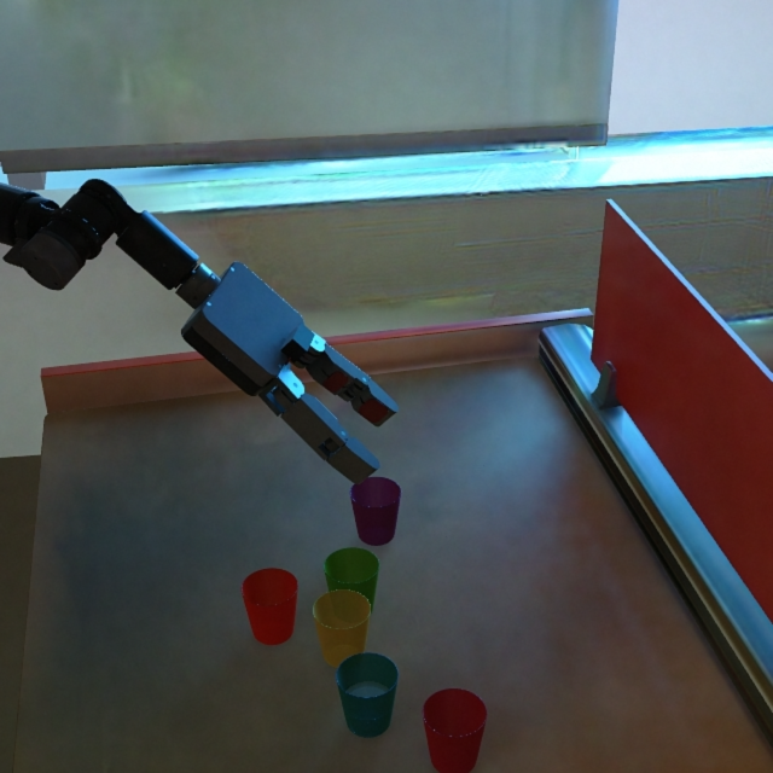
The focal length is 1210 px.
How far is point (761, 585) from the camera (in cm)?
159.2
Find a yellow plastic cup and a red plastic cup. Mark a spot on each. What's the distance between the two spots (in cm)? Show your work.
Yellow plastic cup: at (347, 621), depth ~ 165.1 cm
Red plastic cup: at (265, 592), depth ~ 168.4 cm
Difference in the image plane ~ 12.1 cm
Depth difference = 168.4 - 165.1 = 3.3 cm
Straight-line distance = sqrt(difference in the image plane**2 + depth difference**2) = sqrt(12.1**2 + 3.3**2) = 12.5 cm
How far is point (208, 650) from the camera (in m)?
1.656
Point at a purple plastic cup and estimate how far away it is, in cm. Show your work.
Pixel: (373, 506)
Opposite edges: (375, 477), (375, 545)
Apparent size = 545 - 477 = 68 px
Actual size ~ 10.4 cm
Depth = focal length * actual size / apparent size = 1210 * 10.4 / 68 = 185.1 cm
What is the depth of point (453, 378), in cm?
225.8
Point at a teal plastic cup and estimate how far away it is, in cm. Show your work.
Pixel: (372, 673)
Opposite edges: (367, 652), (367, 737)
Apparent size = 737 - 652 = 85 px
Actual size ~ 10.5 cm
Depth = focal length * actual size / apparent size = 1210 * 10.5 / 85 = 149.5 cm
